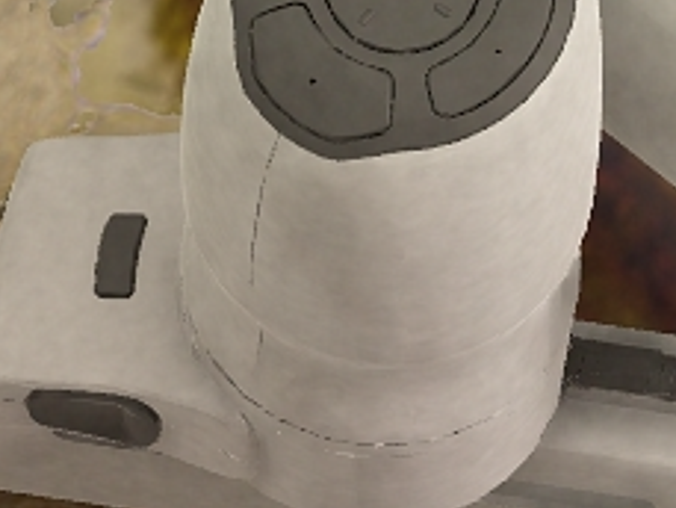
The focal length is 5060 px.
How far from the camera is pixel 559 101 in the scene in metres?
1.001

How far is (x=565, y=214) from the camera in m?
1.038

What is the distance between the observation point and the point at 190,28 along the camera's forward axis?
1.354m

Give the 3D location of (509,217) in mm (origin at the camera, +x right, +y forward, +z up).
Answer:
(34, 1017, 7)

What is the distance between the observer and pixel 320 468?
1.112m

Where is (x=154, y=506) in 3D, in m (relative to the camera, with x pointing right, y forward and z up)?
(-0.044, 1.210, -0.060)

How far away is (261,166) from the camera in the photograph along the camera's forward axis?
1010mm

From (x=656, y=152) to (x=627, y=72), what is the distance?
0.071 feet

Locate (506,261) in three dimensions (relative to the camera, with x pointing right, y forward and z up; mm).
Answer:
(34, 1032, -2)

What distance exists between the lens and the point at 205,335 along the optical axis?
1101 mm

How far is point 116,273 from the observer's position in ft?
3.703

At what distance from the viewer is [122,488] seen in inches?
47.39

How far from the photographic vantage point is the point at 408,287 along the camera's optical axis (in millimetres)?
1027
